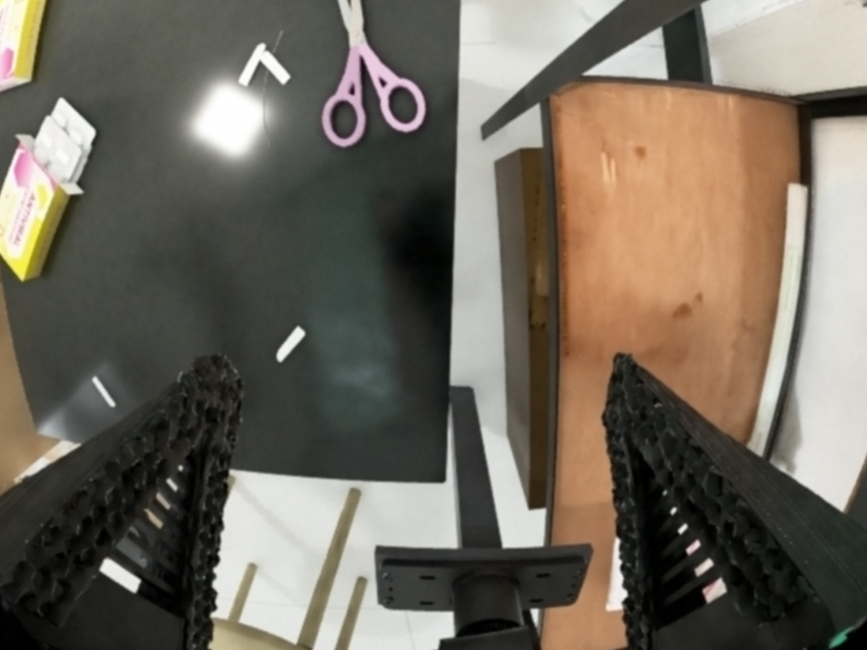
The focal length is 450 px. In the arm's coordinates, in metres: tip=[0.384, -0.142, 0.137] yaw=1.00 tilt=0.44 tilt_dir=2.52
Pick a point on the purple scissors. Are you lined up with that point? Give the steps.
Purple scissors: pixel (355, 29)
Going straight down, the gripper lands at: (428, 252)
Offset right in the image ≈ -0.051 m
Offset up in the image ≈ 0.162 m
Image right, in the arm's axes = (cos(yaw), sin(yaw)) = (cos(1.00), sin(1.00)) = (0.540, 0.841)
Image up, in the arm's axes = (-sin(yaw), cos(yaw)) = (-0.841, 0.540)
Move = offset right × image right + offset up × image up = -0.051 × (0.540, 0.841) + 0.162 × (-0.841, 0.540) = (-0.164, 0.045) m
New position = tip + move = (0.384, -0.142) + (-0.164, 0.045) = (0.220, -0.097) m
Length of the move = √((-0.164)² + 0.045²) = 0.170 m
Lined up (within 0.02 m)? 0.170 ≥ 0.02, so no
